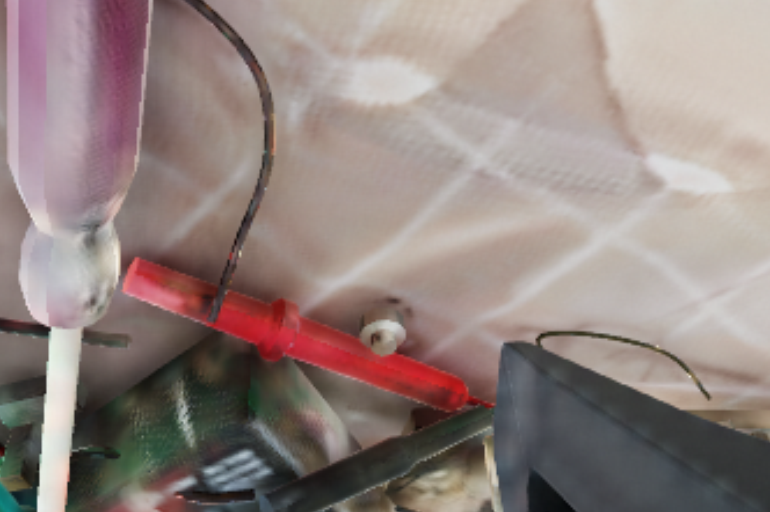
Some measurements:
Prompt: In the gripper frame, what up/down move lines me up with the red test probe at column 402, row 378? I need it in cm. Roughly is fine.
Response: 7 cm down

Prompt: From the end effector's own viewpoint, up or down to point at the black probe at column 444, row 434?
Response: Down

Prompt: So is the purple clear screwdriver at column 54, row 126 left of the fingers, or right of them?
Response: Left

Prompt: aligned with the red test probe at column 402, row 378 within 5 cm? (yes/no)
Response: No

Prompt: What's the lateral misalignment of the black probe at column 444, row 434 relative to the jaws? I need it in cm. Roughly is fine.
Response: 4 cm right

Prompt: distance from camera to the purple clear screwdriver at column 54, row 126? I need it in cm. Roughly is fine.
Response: 16 cm

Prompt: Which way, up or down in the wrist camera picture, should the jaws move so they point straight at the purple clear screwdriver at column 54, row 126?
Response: Up

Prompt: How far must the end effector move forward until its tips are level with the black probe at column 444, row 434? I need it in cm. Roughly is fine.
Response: 10 cm

